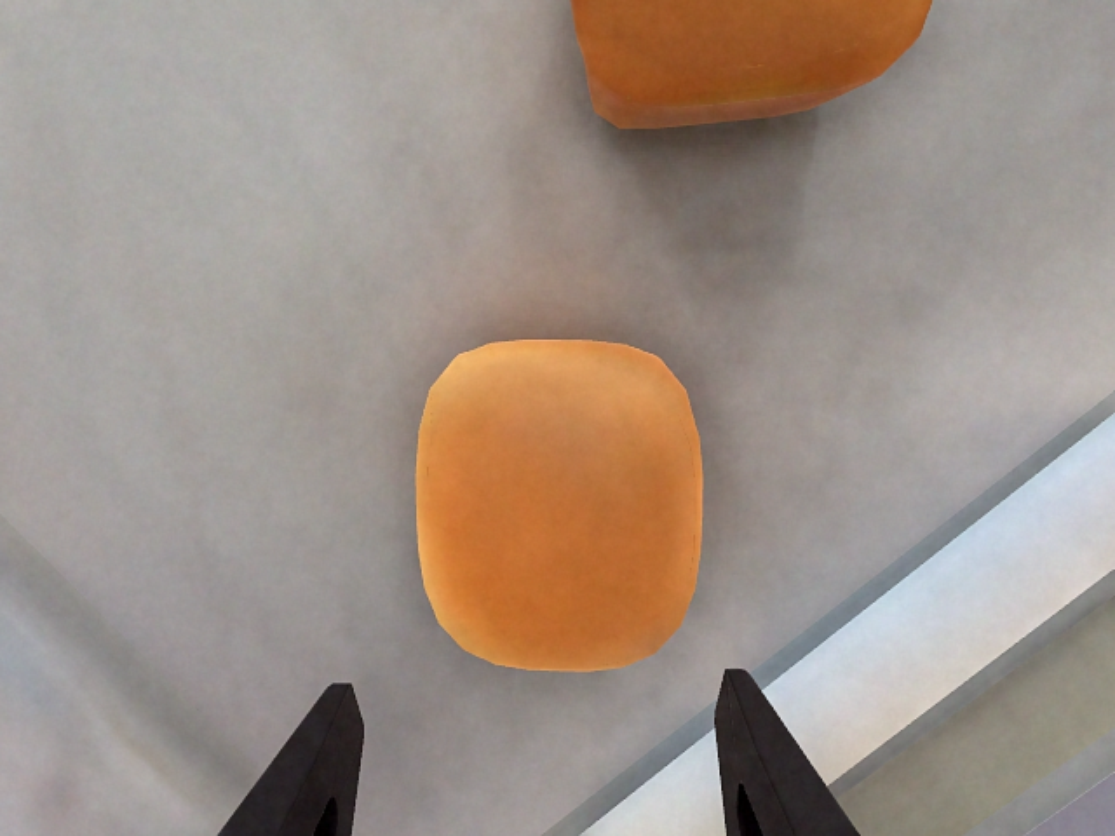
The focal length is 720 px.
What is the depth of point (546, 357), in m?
0.112
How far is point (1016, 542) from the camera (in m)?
0.153
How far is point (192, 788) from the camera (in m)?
0.166
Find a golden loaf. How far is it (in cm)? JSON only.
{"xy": [581, 582], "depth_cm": 11.2}
